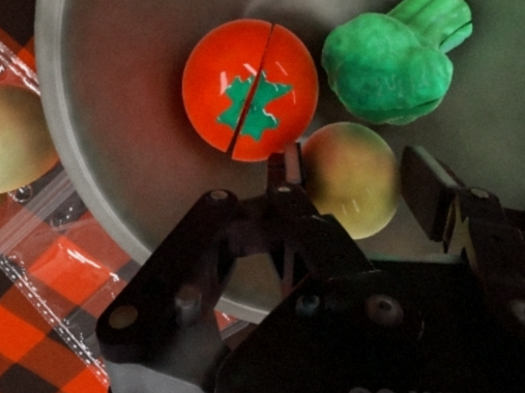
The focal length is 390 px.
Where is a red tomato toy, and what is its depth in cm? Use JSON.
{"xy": [285, 117], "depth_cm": 15.9}
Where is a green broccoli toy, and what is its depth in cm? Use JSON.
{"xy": [399, 62], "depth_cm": 14.4}
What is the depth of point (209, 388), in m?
0.07
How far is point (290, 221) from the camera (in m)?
0.10
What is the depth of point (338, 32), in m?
0.17
